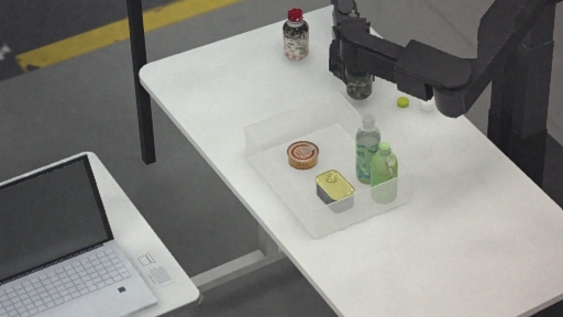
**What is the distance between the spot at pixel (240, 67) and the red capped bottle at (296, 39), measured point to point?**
roughly 0.5 feet

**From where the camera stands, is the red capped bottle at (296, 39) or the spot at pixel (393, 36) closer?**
the red capped bottle at (296, 39)

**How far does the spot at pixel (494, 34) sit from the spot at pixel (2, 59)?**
roughly 7.7 feet

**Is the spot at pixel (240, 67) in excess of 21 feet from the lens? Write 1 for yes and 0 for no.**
0

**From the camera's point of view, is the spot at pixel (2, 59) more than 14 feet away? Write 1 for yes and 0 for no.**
1

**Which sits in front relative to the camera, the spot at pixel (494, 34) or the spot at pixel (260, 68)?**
the spot at pixel (494, 34)

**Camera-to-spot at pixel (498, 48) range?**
roughly 12.9 feet

